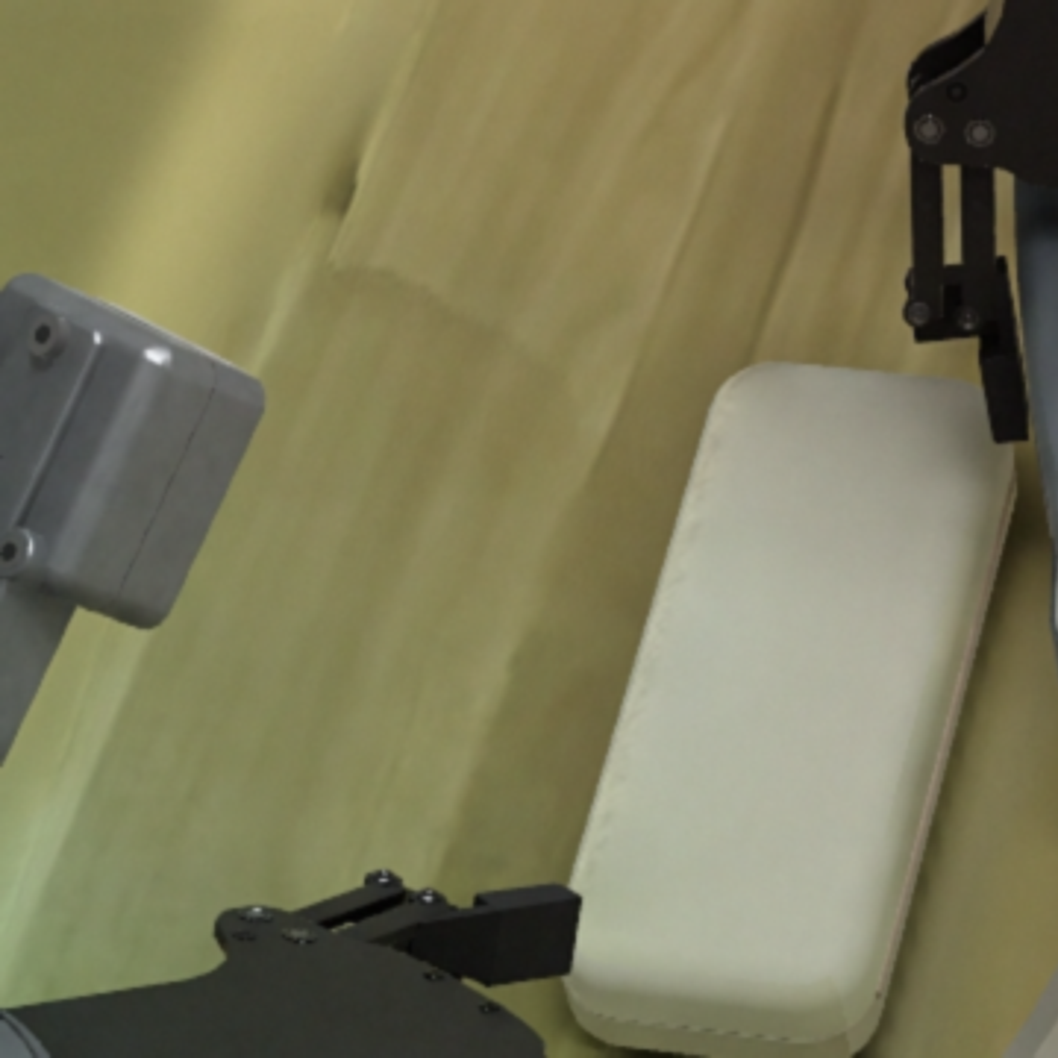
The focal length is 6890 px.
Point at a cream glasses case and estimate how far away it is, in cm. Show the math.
Pixel: (756, 615)
Endpoints: (632, 671), (949, 754)
Size in the image = sqrt((949 - 632)^2 + (754 - 671)^2) = 328 px
Physical size ≈ 6.8 cm
Depth = focal length * physical size / size in the image = 6890 * 6.8 / 328 = 142.8 cm
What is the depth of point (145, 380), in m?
1.047
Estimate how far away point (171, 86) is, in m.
1.596
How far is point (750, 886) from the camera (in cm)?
139.6
